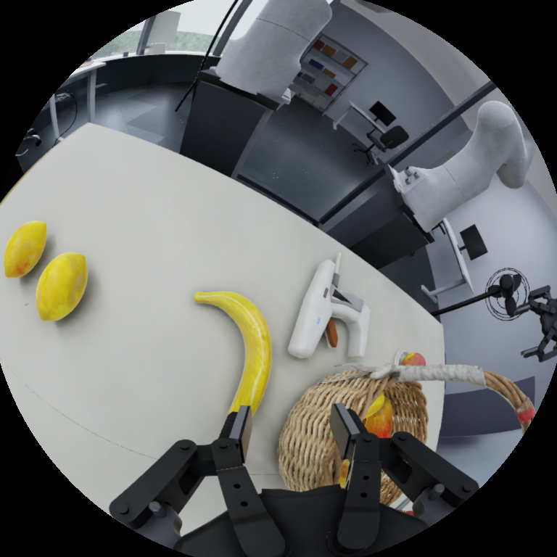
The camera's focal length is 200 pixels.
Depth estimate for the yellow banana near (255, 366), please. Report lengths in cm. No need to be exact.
18 cm
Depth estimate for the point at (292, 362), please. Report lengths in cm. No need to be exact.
24 cm
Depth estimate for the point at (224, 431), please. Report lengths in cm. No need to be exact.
9 cm
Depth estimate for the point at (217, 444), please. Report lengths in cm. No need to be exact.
7 cm
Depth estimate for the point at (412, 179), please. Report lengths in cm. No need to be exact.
39 cm
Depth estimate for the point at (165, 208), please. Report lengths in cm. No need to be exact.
23 cm
